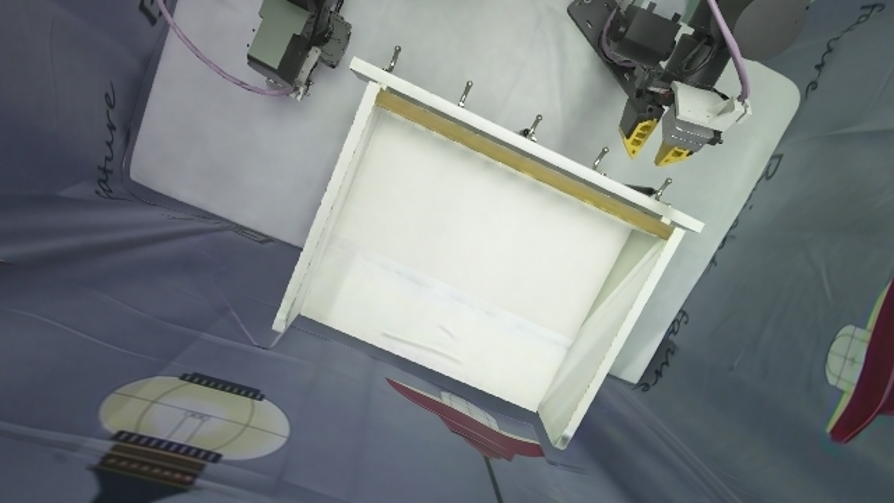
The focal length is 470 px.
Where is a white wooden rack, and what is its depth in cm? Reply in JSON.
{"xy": [545, 245], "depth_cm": 53.0}
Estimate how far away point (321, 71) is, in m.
0.791
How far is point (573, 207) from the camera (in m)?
0.523
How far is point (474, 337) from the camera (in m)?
0.547
